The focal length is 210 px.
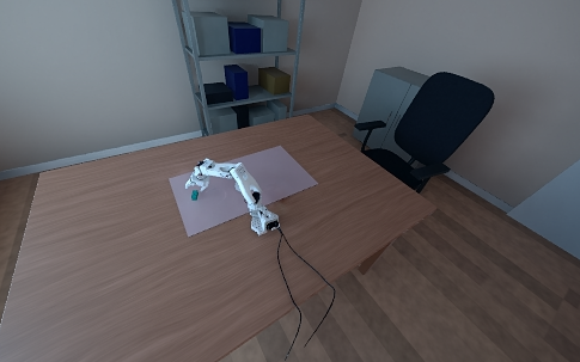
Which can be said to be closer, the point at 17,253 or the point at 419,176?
the point at 419,176

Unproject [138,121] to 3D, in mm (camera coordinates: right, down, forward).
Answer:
(-1549, -601, 2078)

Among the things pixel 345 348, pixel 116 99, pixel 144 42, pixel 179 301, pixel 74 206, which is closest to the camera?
pixel 179 301

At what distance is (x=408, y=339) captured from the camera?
121.9 cm

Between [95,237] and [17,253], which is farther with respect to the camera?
[17,253]

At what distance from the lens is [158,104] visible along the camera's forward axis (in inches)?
82.28

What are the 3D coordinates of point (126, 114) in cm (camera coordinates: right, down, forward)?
(-159.8, -64.5, 198.6)

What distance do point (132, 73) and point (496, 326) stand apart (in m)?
3.339

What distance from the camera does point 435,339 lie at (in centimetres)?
123.5

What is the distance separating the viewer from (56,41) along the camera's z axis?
1.489 m

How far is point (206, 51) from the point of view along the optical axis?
1735 mm

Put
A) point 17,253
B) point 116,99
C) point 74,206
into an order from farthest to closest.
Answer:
point 116,99 > point 17,253 > point 74,206

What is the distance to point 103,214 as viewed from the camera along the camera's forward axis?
77.6cm

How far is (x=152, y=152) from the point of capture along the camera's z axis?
3.526ft

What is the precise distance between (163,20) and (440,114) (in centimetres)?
228.3

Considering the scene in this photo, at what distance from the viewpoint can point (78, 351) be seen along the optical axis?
1.606ft

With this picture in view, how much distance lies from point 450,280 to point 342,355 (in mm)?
982

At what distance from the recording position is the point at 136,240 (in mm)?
714

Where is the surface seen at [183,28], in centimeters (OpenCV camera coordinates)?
(-95.0, -135.2, 184.5)

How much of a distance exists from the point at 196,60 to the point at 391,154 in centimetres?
177.8

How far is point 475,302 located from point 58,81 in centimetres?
349.2

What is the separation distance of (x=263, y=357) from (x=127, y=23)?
2540mm
